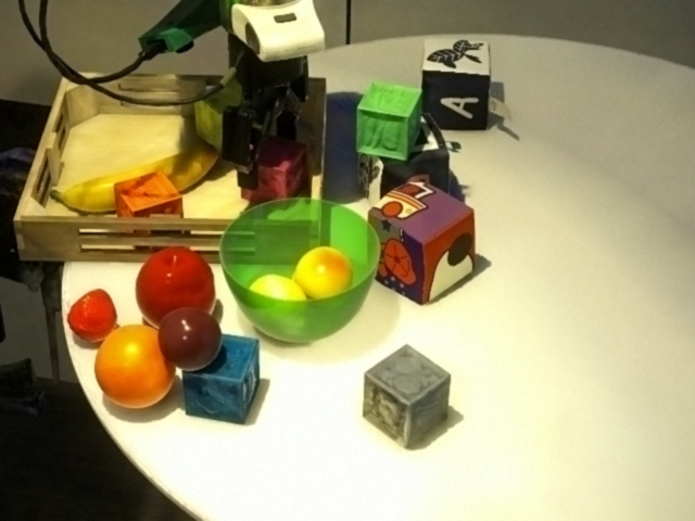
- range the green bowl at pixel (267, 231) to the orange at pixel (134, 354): 0.22 metres
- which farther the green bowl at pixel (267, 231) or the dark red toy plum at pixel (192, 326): the green bowl
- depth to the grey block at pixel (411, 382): 1.13 metres
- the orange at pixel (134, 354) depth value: 1.13 metres
